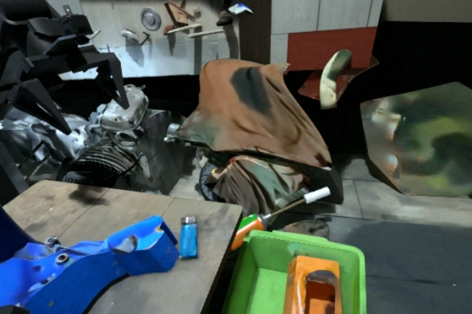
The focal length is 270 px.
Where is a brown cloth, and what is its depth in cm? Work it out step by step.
Location: (233, 90)
Opposite edges: (252, 151), (266, 65)
Apparent size = √((266 - 252)² + (151 - 65)²) = 87 px
Real size ≈ 18.4 cm
Depth = focal length × real size / apparent size = 270 × 18.4 / 87 = 57.1 cm
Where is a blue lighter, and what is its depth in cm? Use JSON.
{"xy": [186, 240], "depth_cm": 39.3}
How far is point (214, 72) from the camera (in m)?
0.61
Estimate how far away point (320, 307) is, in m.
0.51
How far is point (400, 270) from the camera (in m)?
0.60
